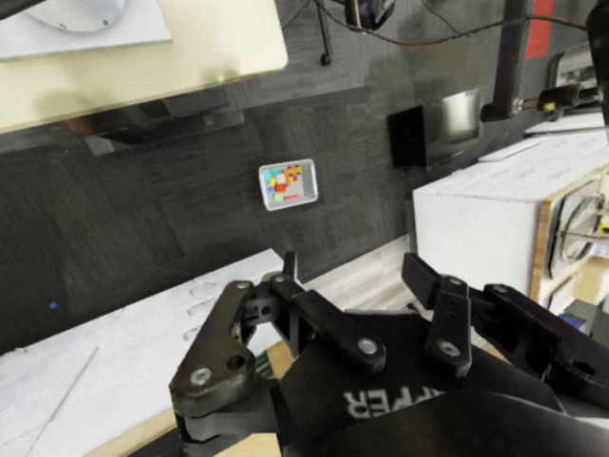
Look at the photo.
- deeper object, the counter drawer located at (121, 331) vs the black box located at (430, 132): the black box
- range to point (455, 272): 162 cm
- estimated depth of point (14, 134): 86 cm
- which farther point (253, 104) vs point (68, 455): point (253, 104)
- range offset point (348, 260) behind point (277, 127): 43 cm
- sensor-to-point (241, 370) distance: 7 cm
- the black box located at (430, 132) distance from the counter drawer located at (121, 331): 186 cm
